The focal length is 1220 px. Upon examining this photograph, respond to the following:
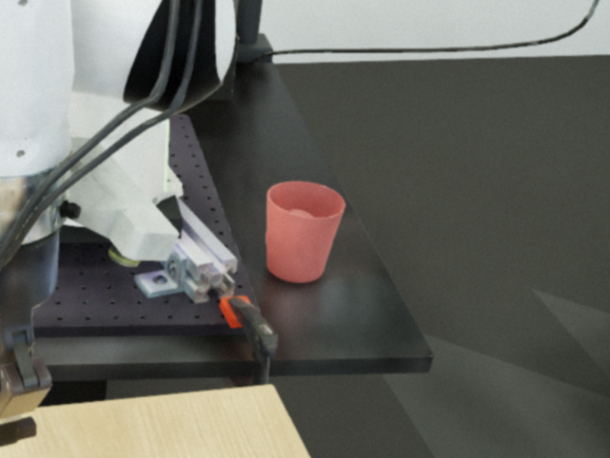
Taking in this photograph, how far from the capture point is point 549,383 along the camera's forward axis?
238.9cm

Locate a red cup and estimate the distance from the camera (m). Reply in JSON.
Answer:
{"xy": [301, 263], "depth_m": 1.210}

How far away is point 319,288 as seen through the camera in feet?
4.013

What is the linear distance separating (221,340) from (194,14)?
45.1 centimetres

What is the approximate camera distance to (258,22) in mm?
1686

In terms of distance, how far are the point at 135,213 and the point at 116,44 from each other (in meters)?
0.105

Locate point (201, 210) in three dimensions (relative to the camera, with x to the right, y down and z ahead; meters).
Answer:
(-0.110, -0.020, 1.303)

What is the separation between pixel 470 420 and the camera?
88.70 inches

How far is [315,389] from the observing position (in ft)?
7.442

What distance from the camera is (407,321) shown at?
119.4cm

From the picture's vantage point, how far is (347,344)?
114.4 centimetres

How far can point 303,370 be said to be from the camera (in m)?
1.119

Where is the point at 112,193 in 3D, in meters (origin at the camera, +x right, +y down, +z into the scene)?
(-0.123, -0.023, 0.773)
